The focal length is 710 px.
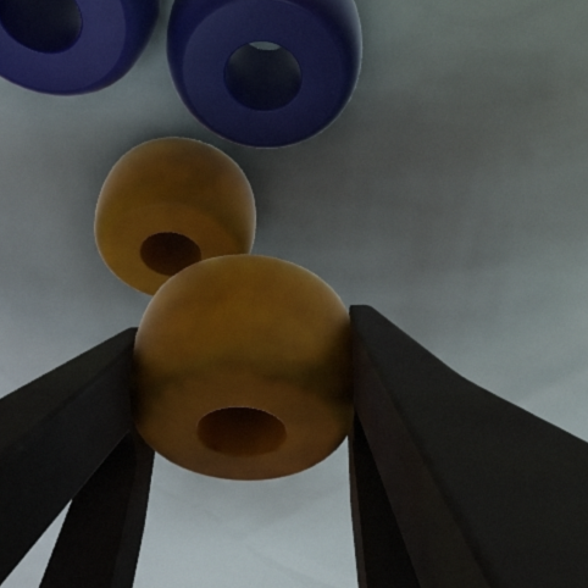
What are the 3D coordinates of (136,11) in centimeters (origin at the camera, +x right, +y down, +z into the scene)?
(-2.1, -3.7, 9.3)

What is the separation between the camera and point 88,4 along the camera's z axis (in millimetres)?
91

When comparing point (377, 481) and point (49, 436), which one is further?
point (377, 481)

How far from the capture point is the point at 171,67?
99mm

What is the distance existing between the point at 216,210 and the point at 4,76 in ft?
0.12

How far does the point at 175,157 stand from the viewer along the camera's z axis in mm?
119

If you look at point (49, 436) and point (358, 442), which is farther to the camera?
point (358, 442)

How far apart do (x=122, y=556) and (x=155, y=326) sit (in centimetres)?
2.7

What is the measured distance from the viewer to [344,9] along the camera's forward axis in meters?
0.10

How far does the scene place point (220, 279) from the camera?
0.267 feet

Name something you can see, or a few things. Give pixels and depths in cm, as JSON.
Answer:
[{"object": "orange bead", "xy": [170, 178], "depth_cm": 11.6}]

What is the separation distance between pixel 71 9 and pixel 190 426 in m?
0.07

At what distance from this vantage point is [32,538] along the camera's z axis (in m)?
0.06

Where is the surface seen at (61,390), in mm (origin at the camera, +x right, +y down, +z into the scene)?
(-22, 9, 67)

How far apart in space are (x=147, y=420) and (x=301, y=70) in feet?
0.17

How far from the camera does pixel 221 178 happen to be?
0.396ft

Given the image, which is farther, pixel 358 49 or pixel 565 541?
pixel 358 49

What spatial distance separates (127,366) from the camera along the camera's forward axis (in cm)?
8.2
